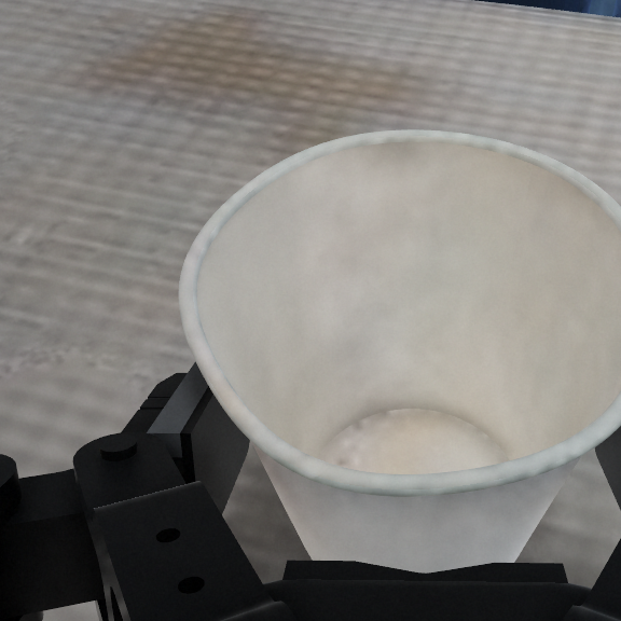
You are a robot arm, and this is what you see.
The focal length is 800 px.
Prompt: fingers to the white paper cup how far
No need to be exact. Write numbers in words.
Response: one inch

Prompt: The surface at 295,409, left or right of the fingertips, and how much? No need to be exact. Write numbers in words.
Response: left by one inch

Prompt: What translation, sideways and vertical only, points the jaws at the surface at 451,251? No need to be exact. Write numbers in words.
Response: right by zero inches / up by one inch

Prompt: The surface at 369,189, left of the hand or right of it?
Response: left

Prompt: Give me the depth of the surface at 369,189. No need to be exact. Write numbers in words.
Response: six inches

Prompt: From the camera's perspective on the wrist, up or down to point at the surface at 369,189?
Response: up

